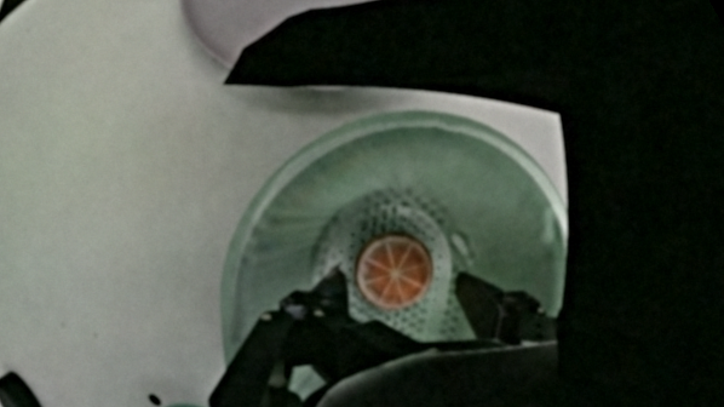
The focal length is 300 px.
From the fingertips, how far forward (along the gripper axis) is the surface at (233, 113)?
1.0 in

To get my fingers lined up with the surface at (233, 113), which way and how far do I move sideways?
left 4.8 in

How far to the left or right of where the gripper is pointing is the surface at (136, 52)?
left 9.0 in

Sideways, where's the surface at (366, 235) compared to the fingertips?
left 0.8 in

Give me the range from the camera to the surface at (136, 52).
8.0 in

